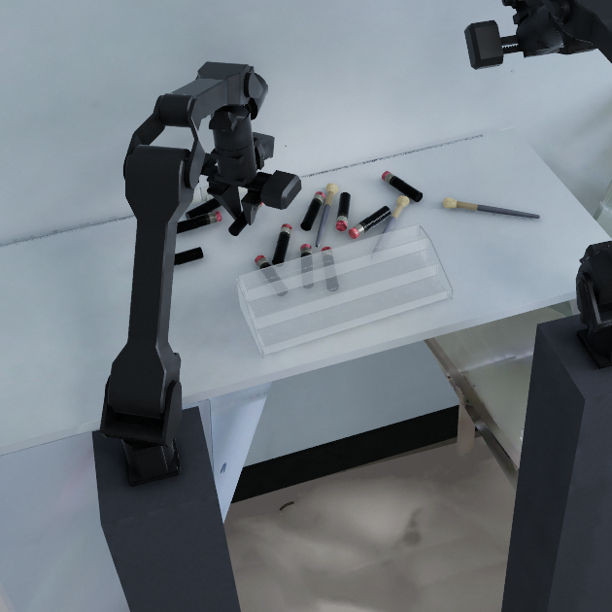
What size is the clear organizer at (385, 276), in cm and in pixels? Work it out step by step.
Physical span ≈ 29.8 cm
Edges: (244, 318), (439, 258)
Span in the image = √((439 − 244)² + (318 − 258)²) = 204 px
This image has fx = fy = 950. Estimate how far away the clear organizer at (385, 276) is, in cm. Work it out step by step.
Depth = focal length × physical span / span in the image = 950 × 29.8 / 204 = 138.8 cm
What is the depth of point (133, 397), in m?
1.101
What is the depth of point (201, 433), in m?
1.208
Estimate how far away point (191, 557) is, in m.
1.198
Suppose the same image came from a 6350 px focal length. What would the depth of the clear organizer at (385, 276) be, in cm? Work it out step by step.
Depth = focal length × physical span / span in the image = 6350 × 29.8 / 204 = 927.6 cm
